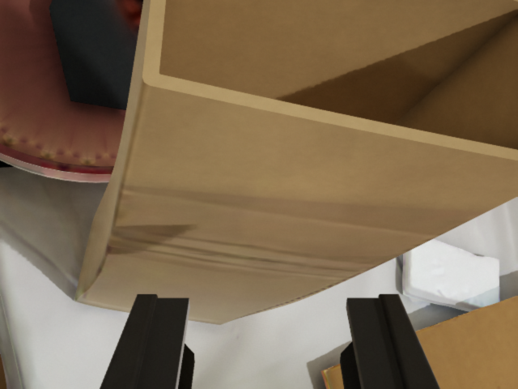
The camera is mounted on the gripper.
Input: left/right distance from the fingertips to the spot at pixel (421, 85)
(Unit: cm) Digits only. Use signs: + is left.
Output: -5.4
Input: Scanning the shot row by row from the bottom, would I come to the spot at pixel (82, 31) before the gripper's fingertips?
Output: no
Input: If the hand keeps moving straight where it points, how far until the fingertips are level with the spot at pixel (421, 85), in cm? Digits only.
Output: 8.6
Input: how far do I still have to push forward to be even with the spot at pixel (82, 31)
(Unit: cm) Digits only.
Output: 26.8
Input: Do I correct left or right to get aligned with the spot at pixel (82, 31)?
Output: left
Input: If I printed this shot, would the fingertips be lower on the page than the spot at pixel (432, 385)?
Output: no
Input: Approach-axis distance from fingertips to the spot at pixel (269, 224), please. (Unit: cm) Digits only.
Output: 4.4
